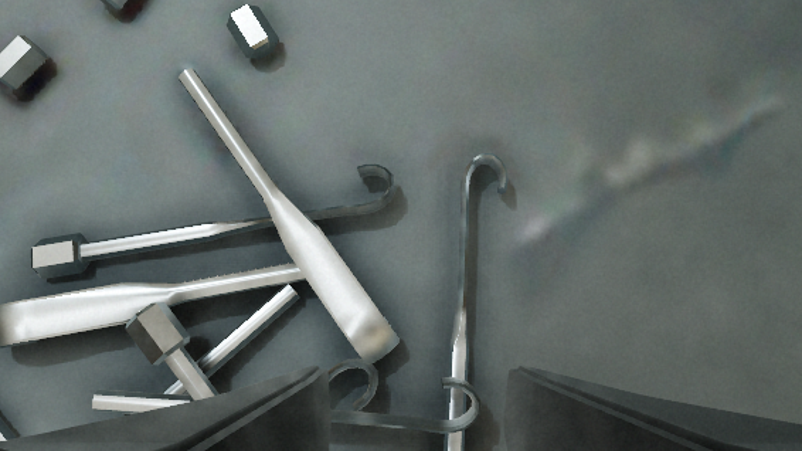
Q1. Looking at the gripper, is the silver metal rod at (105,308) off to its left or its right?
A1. I'd say left.

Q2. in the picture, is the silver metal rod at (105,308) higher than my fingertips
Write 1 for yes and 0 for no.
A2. 1.

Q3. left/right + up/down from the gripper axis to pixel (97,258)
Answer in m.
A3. Aligning the claw with pixel (97,258) in the gripper frame takes 0.086 metres left and 0.043 metres down.

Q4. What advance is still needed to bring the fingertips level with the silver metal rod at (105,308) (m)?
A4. Close to 0.071 metres.

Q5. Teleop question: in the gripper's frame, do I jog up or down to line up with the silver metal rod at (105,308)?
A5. It's down in the gripper's frame.

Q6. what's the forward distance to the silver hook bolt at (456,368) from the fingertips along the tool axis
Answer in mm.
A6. 63 millimetres more.

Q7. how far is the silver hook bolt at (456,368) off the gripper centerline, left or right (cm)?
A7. I'd say 1.3 centimetres right.

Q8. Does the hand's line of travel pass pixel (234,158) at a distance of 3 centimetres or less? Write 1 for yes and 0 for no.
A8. 0

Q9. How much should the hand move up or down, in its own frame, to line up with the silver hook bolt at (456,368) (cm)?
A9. Move the gripper 6.1 centimetres down.

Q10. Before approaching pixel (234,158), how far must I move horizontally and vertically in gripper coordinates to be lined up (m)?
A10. It's 0.048 metres left and 0.020 metres down in the gripper's frame.

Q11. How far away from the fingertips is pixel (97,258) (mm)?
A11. Estimated at 128 millimetres.

